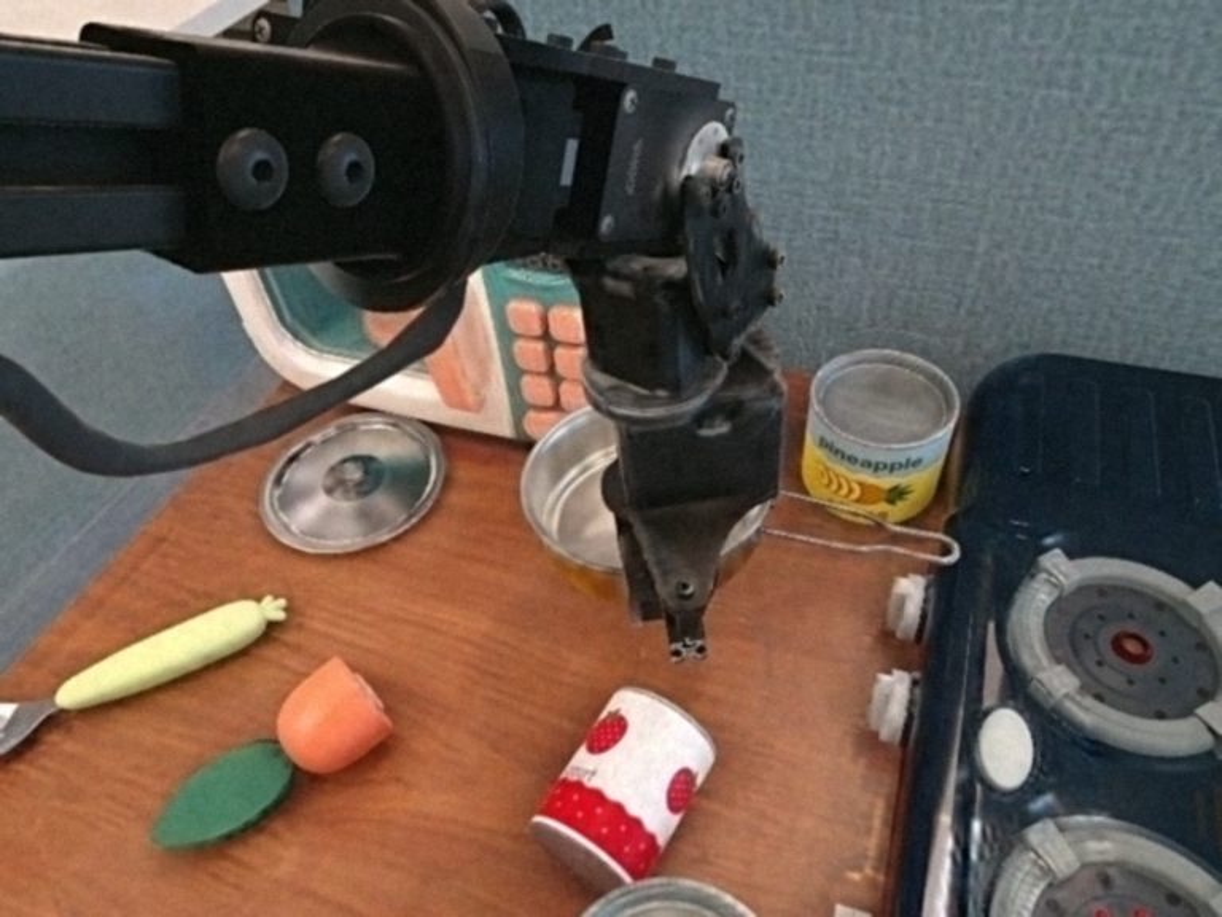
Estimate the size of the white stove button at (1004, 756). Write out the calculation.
Real span ≈ 2.9 cm
Edge pixels: (1004, 708), (1004, 791)
Span in the image = 791 - 708 = 83 px
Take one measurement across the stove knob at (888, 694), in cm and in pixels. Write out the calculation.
Real span ≈ 2.7 cm
Edge pixels: (879, 739), (894, 668)
Span in the image = sqrt((894 - 879)^2 + (739 - 668)^2) = 73 px
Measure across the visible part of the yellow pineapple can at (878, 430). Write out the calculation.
Real span ≈ 6.5 cm
Edge pixels: (808, 409), (946, 452)
Span in the image = sqrt((946 - 808)^2 + (452 - 409)^2) = 145 px
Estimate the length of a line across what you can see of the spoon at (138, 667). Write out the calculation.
Real span ≈ 2.0 cm
Edge pixels: (129, 646), (147, 688)
Span in the image = sqrt((147 - 129)^2 + (688 - 646)^2) = 46 px
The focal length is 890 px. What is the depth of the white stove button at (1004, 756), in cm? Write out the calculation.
Depth = focal length * real span / span in the image = 890 * 2.9 / 83 = 31.1 cm
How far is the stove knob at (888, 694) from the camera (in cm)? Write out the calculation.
Depth = focal length * real span / span in the image = 890 * 2.7 / 73 = 32.9 cm
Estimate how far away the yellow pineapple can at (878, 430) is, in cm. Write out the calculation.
Depth = focal length * real span / span in the image = 890 * 6.5 / 145 = 39.9 cm
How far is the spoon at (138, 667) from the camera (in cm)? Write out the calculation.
Depth = focal length * real span / span in the image = 890 * 2.0 / 46 = 38.7 cm
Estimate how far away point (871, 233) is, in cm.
44.1
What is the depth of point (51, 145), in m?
0.094
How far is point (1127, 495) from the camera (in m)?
0.375
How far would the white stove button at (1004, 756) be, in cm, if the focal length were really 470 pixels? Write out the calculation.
Depth = focal length * real span / span in the image = 470 * 2.9 / 83 = 16.4 cm
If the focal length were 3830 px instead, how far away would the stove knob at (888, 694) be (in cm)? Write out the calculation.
Depth = focal length * real span / span in the image = 3830 * 2.7 / 73 = 141.7 cm
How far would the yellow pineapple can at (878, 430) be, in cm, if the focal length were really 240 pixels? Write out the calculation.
Depth = focal length * real span / span in the image = 240 * 6.5 / 145 = 10.8 cm
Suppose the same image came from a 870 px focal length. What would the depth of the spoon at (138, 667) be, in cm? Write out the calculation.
Depth = focal length * real span / span in the image = 870 * 2.0 / 46 = 37.8 cm
